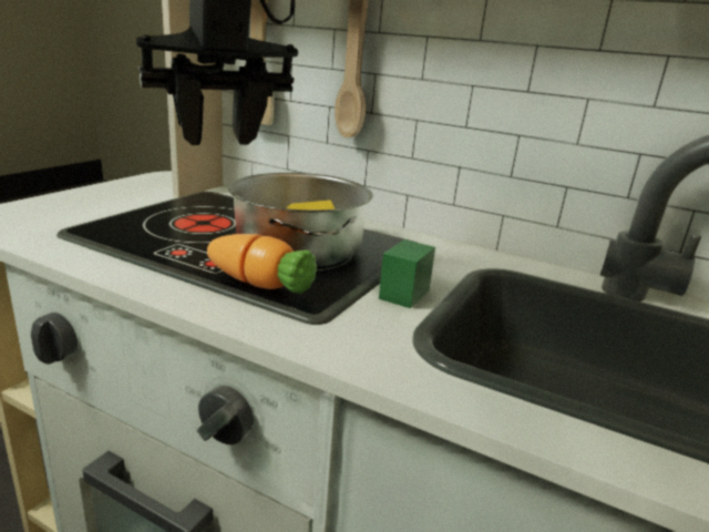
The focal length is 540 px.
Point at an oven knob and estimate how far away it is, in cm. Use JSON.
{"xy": [217, 409], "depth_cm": 35.7}
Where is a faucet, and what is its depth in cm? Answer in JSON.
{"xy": [653, 192], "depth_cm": 40.4}
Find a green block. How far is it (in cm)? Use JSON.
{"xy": [410, 264], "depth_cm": 37.8}
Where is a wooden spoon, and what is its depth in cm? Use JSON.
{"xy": [352, 123], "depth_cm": 52.5}
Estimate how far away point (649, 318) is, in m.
0.412
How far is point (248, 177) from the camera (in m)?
0.478
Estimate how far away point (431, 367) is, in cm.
32.1
